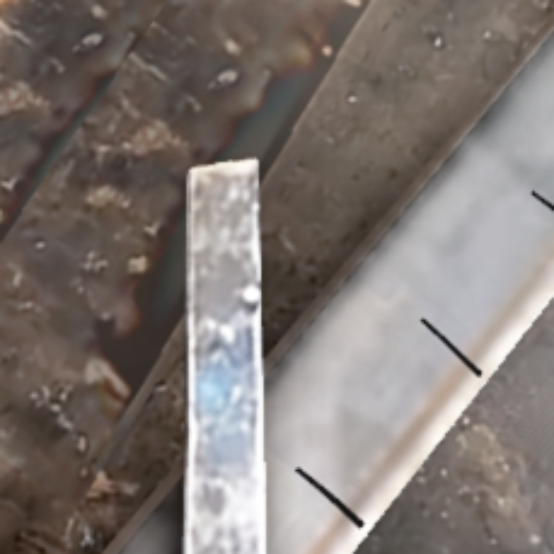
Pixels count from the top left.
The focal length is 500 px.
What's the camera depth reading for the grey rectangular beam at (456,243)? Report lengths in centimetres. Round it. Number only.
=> 16
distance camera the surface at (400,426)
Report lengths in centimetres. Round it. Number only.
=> 14
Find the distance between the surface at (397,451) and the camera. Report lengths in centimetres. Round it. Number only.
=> 14
